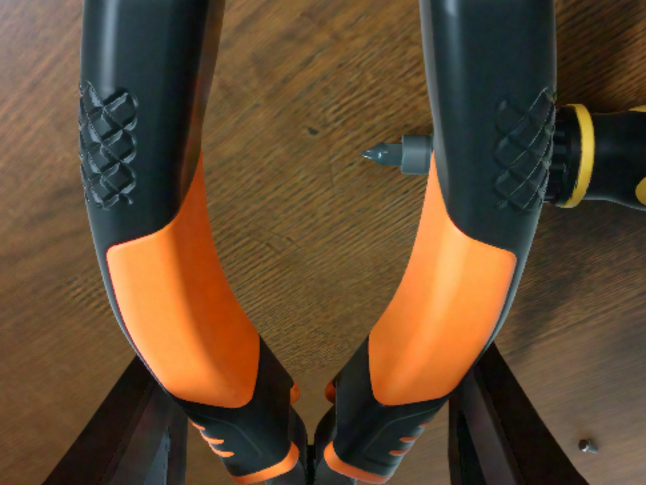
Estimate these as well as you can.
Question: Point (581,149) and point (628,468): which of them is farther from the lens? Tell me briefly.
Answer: Point (628,468).

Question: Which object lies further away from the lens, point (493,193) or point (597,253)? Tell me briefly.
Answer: The more distant is point (597,253).

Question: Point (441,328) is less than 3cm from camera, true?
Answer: no

